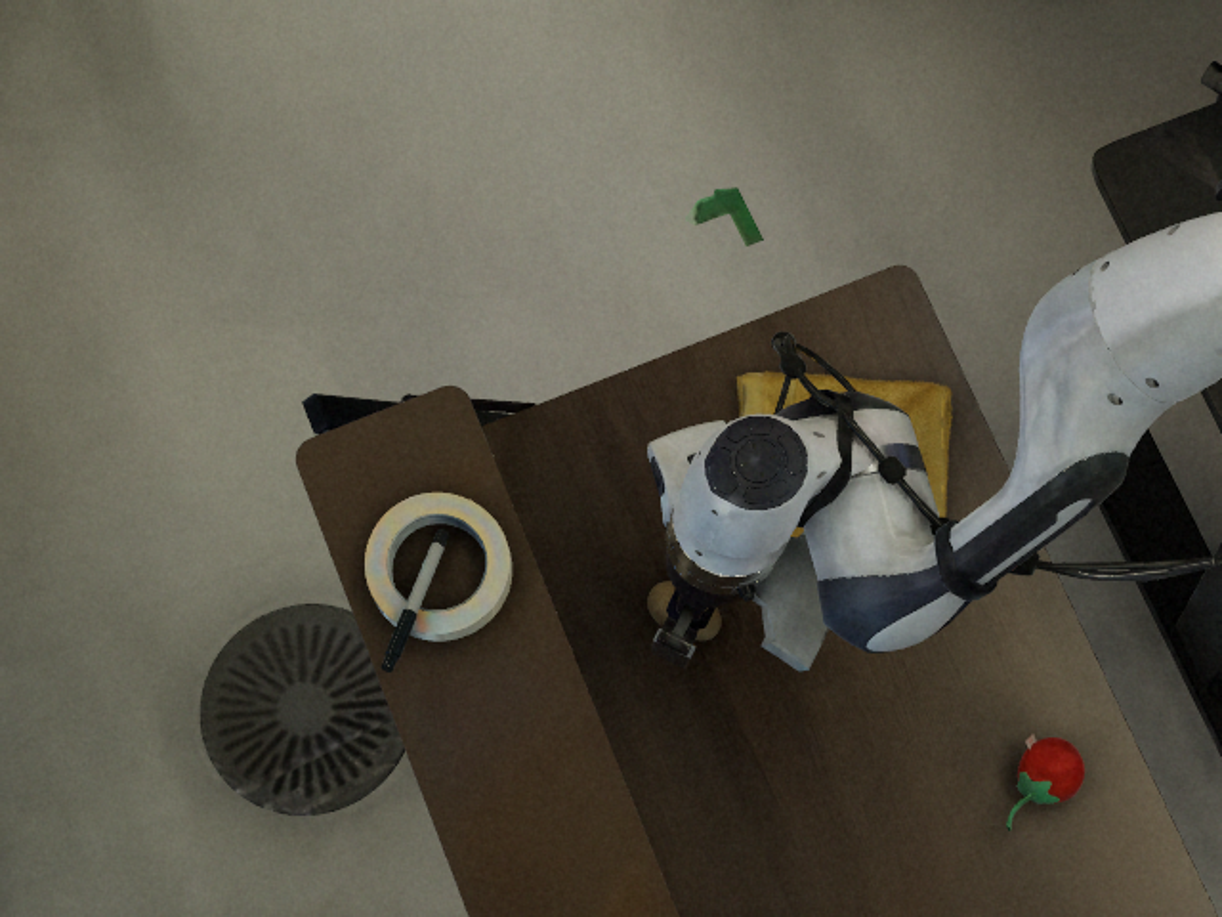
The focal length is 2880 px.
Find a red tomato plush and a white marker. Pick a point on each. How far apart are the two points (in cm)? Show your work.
Red tomato plush: at (1045, 774), depth ≈ 225.2 cm
White marker: at (415, 595), depth ≈ 219.6 cm
Offset in the image plane ≈ 51.0 cm
Depth offset = 225.2 - 219.6 = 5.6 cm
Straight-line distance = √(offset in the image plane² + depth offset²) = √(51.0² + 5.6²) = 51.3 cm
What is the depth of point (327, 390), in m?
3.18
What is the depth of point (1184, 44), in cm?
326.9
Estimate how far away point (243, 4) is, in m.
3.33
